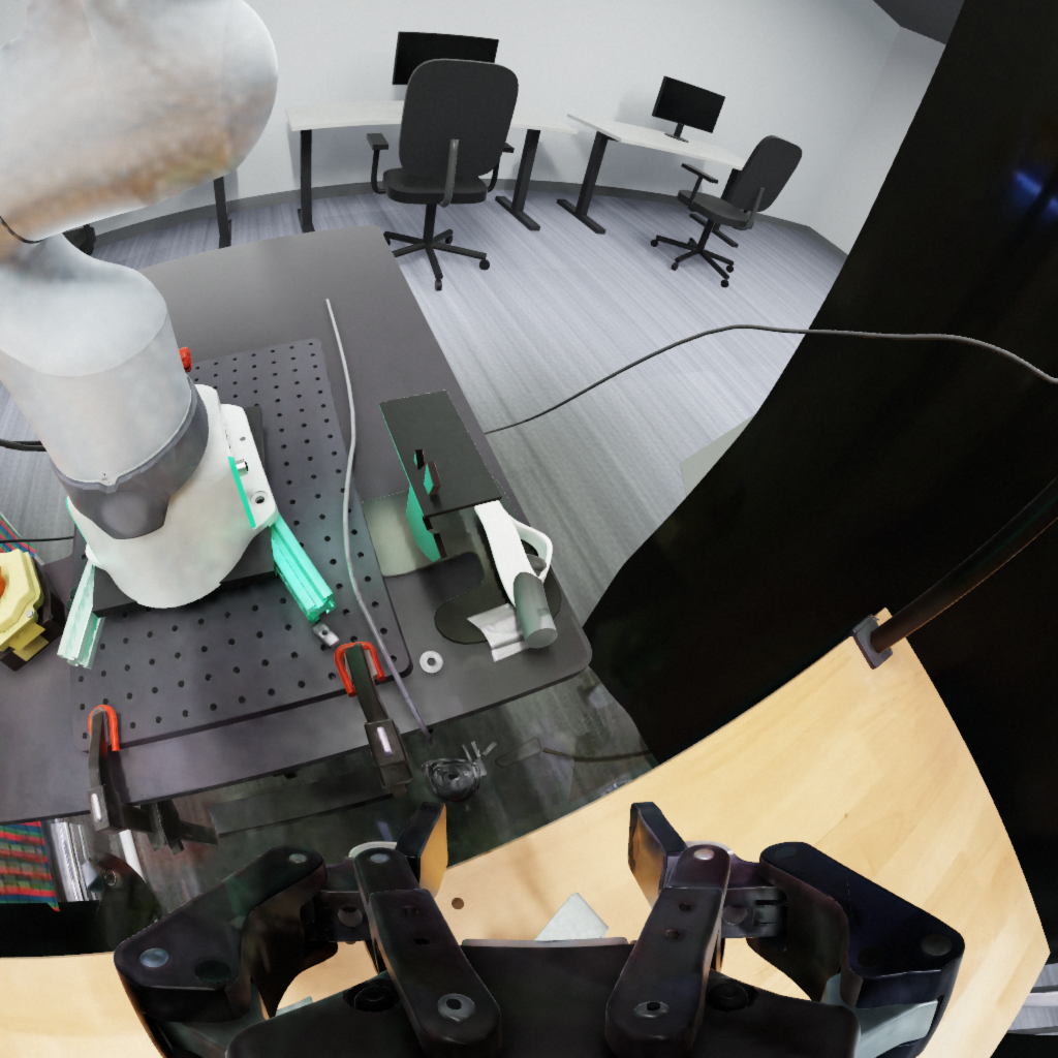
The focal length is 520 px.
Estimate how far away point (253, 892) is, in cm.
7.4
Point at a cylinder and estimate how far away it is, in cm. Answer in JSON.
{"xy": [522, 579], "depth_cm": 42.4}
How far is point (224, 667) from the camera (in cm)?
35.2
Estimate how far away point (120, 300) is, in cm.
19.5
